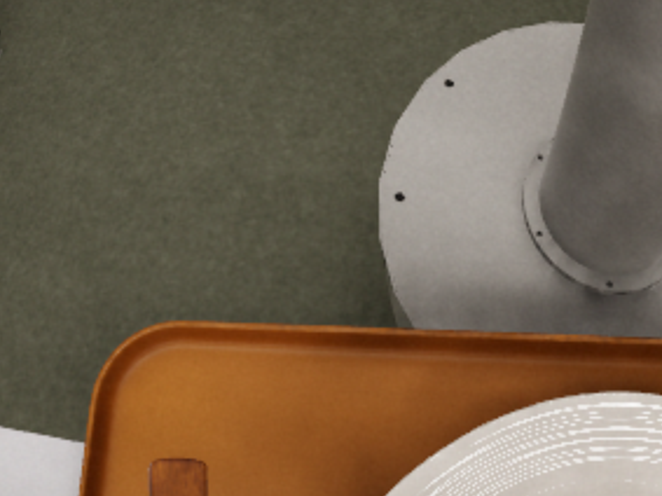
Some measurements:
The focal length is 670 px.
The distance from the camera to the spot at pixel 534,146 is 73 cm.
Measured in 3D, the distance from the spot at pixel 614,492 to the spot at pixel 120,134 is 110 cm.
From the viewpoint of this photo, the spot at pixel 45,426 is 97 cm away.
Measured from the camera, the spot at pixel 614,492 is 20 cm away.
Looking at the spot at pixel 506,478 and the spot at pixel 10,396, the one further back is the spot at pixel 10,396.
